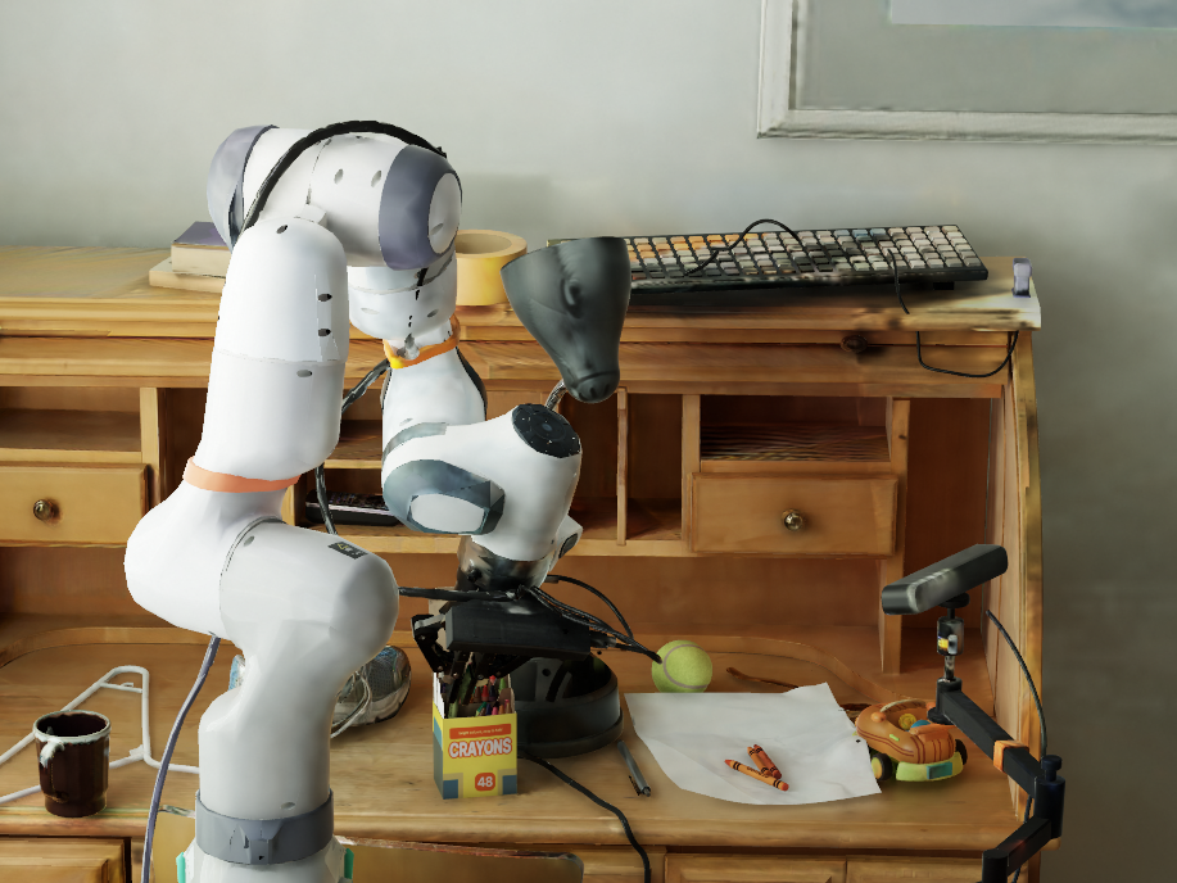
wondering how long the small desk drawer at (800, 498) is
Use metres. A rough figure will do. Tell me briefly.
0.2 m or so.

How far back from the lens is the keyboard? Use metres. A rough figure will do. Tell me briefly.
4.1 m, roughly.

